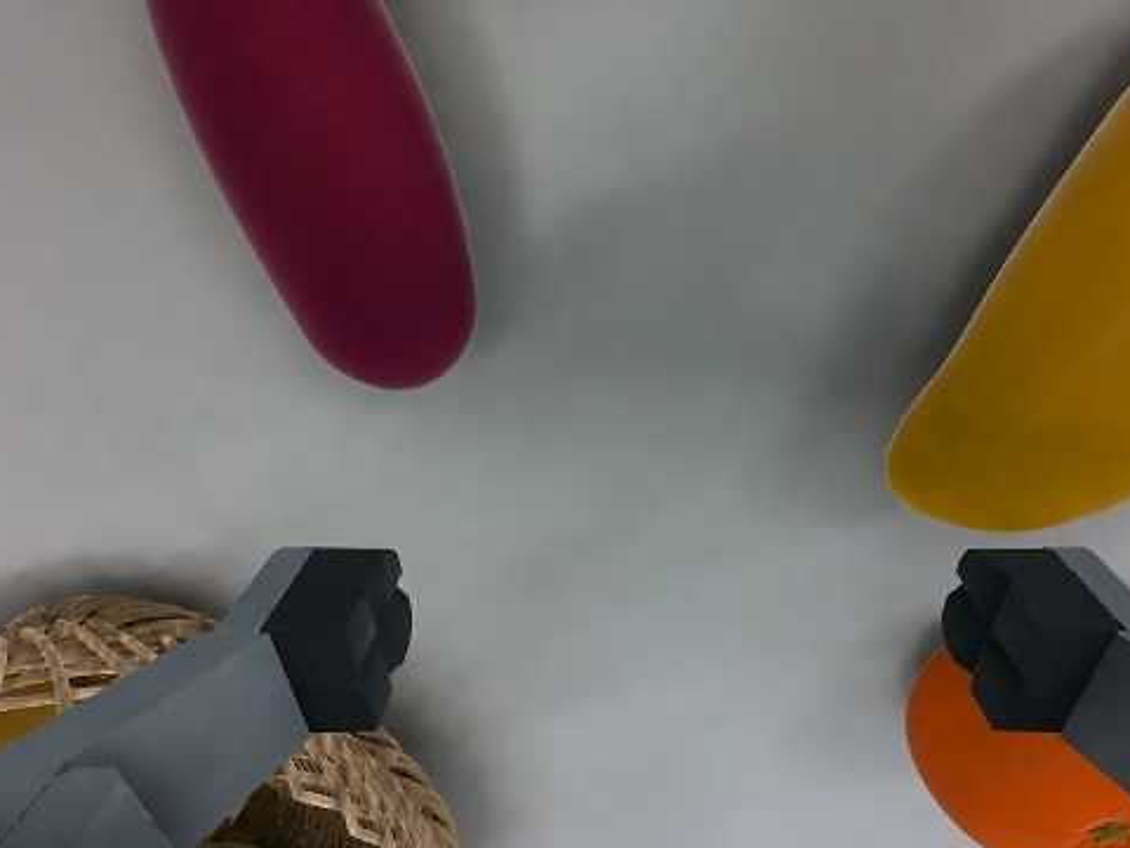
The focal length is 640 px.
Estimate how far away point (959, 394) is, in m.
0.131
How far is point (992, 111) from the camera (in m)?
0.135
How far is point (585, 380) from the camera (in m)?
0.169
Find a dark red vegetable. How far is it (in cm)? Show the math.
Location: (394, 309)
Edges: (233, 215), (437, 128)
Span in pixels = sqrt((437 - 233)^2 + (215 - 128)^2) = 222 px
True span ≈ 4.1 cm
Distance from the camera = focal length * true span / span in pixels = 640 * 4.1 / 222 = 11.8 cm
